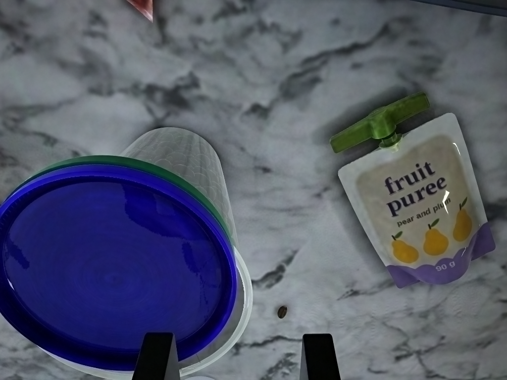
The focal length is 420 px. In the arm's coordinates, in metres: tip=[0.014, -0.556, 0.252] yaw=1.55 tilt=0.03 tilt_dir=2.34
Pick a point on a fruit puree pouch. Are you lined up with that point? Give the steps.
Fruit puree pouch: at (440, 223)
Where the gripper would land: (241, 134)
Error right in the picture ≈ 0.125 m
Error up in the picture ≈ -0.050 m
Picture right, in the arm's axes = (cos(yaw), sin(yaw)) = (cos(1.55), sin(1.55)) = (0.021, 1.000)
Picture up, in the arm's axes = (-sin(yaw), cos(yaw)) = (-1.000, 0.021)
Move = error right × picture right + error up × picture up = 0.125 × (0.021, 1.000) + (-0.050) × (-1.000, 0.021) = (0.053, 0.124) m
New position = tip + move = (0.014, -0.556) + (0.053, 0.124) = (0.067, -0.432) m
Length of the move = √(0.053² + 0.124²) = 0.135 m
Lined up (within 0.02 m)? 0.135 ≥ 0.02, so no
